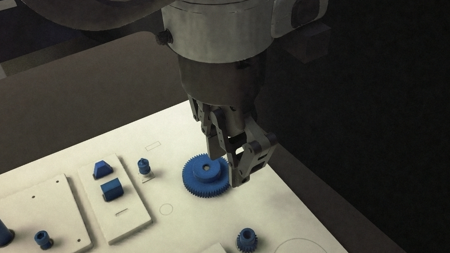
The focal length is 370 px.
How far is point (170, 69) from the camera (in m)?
0.641
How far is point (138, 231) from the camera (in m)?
0.408
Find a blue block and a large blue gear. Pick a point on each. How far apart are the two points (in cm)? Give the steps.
Blue block: pixel (114, 190), depth ≈ 42.2 cm
Large blue gear: pixel (216, 184), depth ≈ 44.3 cm
Gap across the image ≈ 11.6 cm
Depth gap = 44.3 - 42.2 = 2.1 cm
Total distance = sqrt(gap across the image^2 + depth gap^2) = sqrt(11.6^2 + 2.1^2) = 11.8 cm
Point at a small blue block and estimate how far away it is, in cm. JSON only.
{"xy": [100, 172], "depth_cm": 44.7}
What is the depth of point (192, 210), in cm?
42.8
